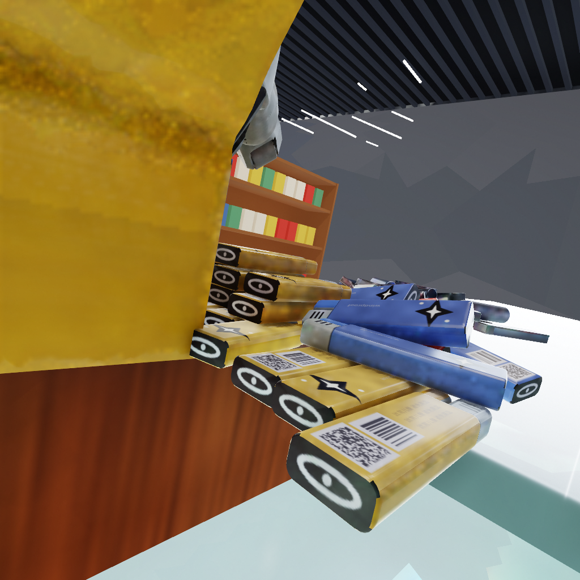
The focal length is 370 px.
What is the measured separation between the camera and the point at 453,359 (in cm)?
14.5

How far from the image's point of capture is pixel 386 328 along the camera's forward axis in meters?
0.176

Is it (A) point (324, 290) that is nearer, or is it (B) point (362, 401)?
(B) point (362, 401)

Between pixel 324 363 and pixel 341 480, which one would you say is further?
pixel 324 363

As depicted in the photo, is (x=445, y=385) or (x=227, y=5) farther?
(x=445, y=385)

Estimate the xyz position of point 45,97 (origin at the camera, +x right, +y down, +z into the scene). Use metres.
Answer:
(-0.069, -0.054, 0.105)

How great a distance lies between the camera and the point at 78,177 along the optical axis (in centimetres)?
11.4

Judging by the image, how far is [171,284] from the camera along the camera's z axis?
14.3cm

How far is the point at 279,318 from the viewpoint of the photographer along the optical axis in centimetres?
19.9

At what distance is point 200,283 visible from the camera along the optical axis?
152 millimetres

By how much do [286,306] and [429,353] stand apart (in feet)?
0.265

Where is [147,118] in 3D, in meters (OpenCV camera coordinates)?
(-0.048, -0.058, 0.126)

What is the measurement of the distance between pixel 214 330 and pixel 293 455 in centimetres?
8.0

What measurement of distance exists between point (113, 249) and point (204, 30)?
0.249 feet

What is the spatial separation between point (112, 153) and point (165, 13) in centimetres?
4.4

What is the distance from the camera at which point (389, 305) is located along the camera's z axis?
0.620ft

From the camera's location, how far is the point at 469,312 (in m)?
0.166

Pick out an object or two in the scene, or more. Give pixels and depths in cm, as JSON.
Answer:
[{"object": "thin rectangular block", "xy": [509, 331], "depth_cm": 44.6}]
